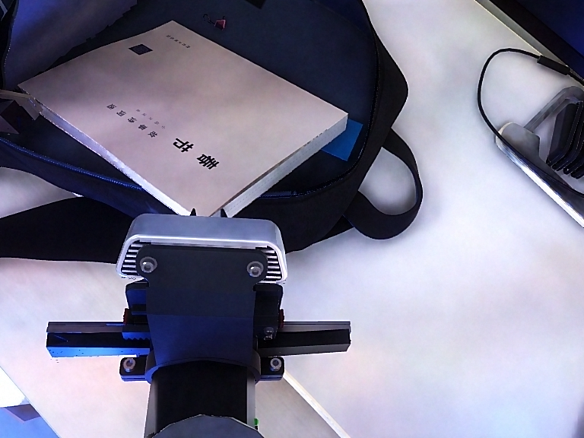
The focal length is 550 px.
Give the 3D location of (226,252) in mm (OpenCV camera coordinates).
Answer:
(-28, 14, 236)

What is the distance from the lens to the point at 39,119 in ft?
1.513

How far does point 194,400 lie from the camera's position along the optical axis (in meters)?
0.269

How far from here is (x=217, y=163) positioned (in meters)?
0.390

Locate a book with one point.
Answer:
(160, 125)

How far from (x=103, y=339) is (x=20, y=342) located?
0.702 feet

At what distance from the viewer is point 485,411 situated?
0.446m

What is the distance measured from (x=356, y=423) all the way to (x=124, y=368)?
209 millimetres

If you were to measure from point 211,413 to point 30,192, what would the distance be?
353mm

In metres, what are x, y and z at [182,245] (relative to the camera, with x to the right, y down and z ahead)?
(-0.047, 0.012, 0.237)

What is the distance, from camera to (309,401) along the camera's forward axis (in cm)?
43.7

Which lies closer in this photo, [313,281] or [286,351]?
[286,351]

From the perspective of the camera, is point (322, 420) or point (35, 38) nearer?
point (35, 38)

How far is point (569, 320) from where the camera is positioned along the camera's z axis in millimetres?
485

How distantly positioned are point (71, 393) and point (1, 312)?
0.311 feet

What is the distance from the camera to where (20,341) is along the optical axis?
18.66 inches

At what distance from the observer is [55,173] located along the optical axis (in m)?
0.420

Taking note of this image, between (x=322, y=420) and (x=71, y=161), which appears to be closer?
(x=71, y=161)
